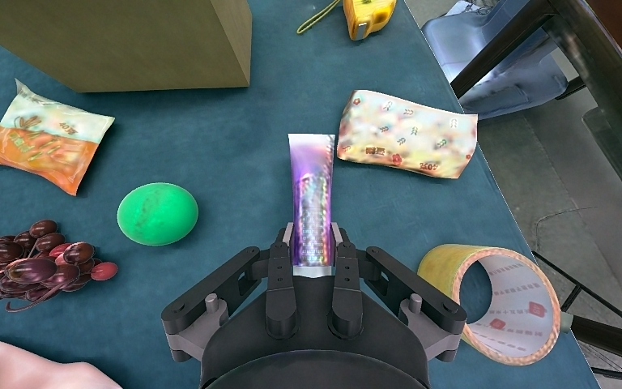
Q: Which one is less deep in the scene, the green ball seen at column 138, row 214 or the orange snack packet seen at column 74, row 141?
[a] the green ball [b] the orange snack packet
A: a
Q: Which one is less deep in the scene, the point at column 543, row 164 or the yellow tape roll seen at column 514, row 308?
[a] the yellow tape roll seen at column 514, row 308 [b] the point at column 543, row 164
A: a
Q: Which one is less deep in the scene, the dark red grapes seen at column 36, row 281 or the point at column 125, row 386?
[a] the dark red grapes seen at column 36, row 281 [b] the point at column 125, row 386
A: a
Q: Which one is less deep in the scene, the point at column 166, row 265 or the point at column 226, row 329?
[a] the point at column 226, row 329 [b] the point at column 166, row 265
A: a
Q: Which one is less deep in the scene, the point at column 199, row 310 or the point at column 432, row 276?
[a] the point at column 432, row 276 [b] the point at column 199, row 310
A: b
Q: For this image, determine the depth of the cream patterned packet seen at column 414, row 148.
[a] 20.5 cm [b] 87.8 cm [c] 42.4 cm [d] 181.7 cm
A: a
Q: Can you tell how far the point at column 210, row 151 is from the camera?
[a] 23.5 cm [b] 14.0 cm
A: a
